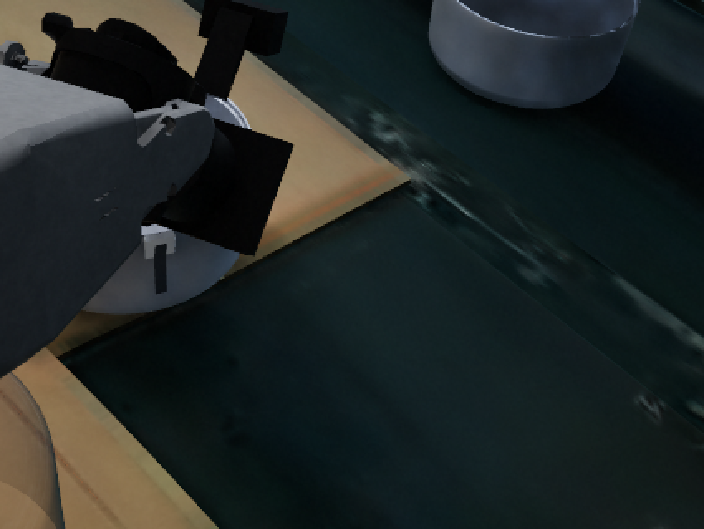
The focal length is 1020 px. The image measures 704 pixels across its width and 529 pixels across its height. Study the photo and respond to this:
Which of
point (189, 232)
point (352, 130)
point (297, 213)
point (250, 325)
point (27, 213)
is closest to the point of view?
point (27, 213)

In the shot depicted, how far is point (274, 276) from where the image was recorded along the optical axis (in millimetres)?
699

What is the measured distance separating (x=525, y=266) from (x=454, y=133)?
15.5cm

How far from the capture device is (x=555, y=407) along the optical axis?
2.124 feet

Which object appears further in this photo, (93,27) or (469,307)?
(93,27)

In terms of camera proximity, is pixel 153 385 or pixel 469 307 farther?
pixel 469 307

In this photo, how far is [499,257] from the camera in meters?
0.732

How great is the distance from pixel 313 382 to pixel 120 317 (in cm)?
13.1

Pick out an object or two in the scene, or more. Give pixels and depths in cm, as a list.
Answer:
- bowl [545,52]: 80.8 cm

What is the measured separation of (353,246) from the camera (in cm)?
72.6

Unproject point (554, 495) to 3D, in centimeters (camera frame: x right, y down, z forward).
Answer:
(11.8, 13.5, 60.3)

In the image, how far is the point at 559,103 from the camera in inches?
33.49

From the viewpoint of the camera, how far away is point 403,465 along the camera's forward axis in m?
0.606

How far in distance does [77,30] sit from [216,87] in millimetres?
135

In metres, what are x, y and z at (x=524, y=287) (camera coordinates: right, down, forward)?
(0.120, 0.016, 0.716)

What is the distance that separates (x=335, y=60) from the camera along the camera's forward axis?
0.885m

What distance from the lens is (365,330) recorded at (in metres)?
0.674

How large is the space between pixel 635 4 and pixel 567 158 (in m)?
0.149
